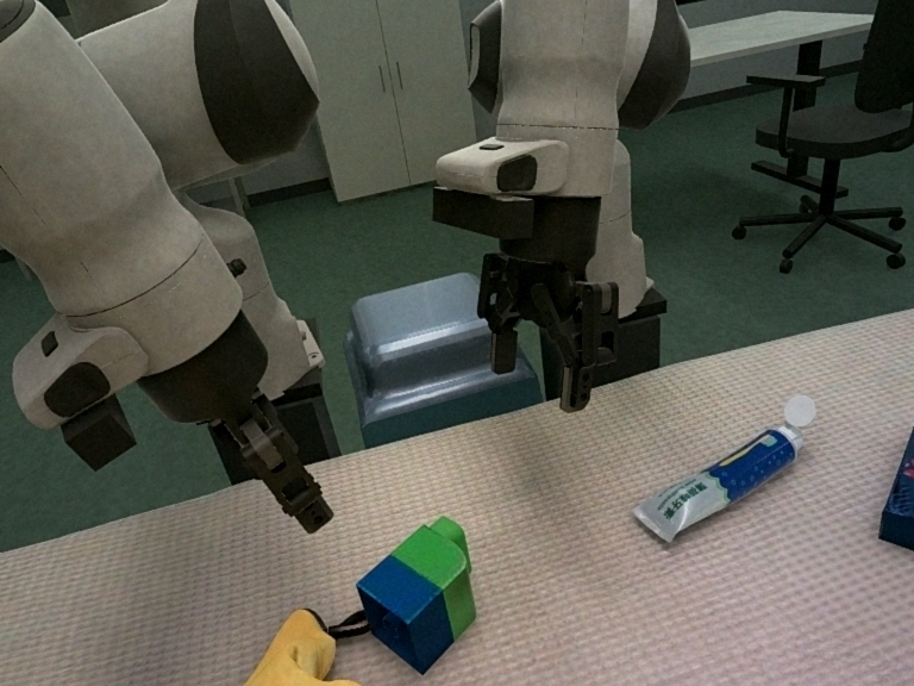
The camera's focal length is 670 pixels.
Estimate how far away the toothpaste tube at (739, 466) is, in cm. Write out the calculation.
Real span ≈ 20.0 cm
Edge pixels: (649, 529), (816, 414)
Apparent span = √((816 - 649)² + (529 - 414)²) = 203 px
Distance from the camera = focal length × real span / apparent span = 670 × 20.0 / 203 = 66.0 cm
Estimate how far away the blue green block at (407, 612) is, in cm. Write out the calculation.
Real span ≈ 9.1 cm
Edge pixels: (364, 576), (449, 647)
Apparent span = √((449 - 364)² + (647 - 576)²) = 111 px
Distance from the camera = focal length × real span / apparent span = 670 × 9.1 / 111 = 54.9 cm
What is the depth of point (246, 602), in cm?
61.9
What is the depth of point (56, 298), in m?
0.343
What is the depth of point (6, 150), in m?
0.288
